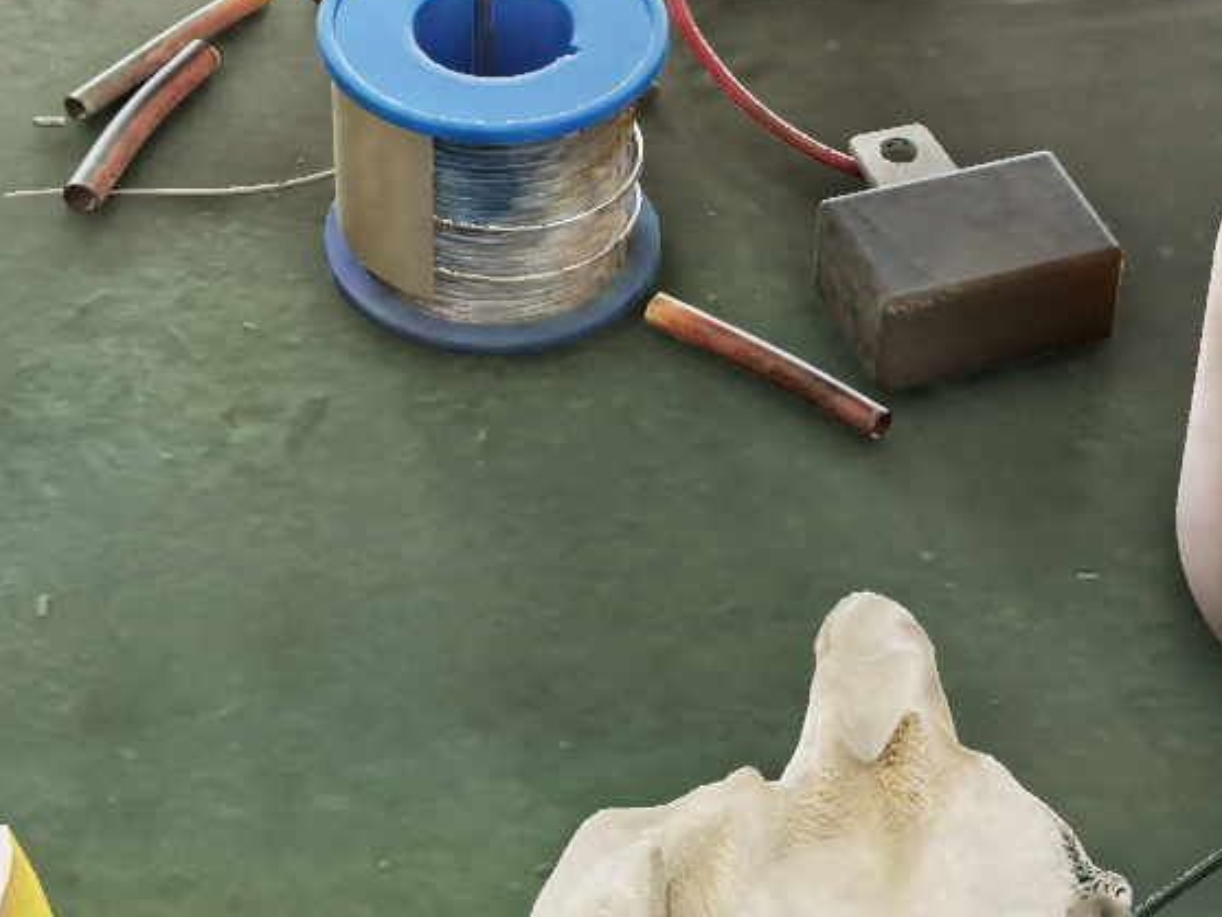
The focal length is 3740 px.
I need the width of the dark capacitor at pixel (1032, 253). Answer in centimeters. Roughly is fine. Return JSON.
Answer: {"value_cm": 4}
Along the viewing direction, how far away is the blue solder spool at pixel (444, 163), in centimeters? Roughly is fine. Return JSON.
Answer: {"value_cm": 51}
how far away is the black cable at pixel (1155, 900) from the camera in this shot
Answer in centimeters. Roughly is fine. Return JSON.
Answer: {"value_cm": 37}
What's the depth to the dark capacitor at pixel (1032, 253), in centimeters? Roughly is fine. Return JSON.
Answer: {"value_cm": 52}
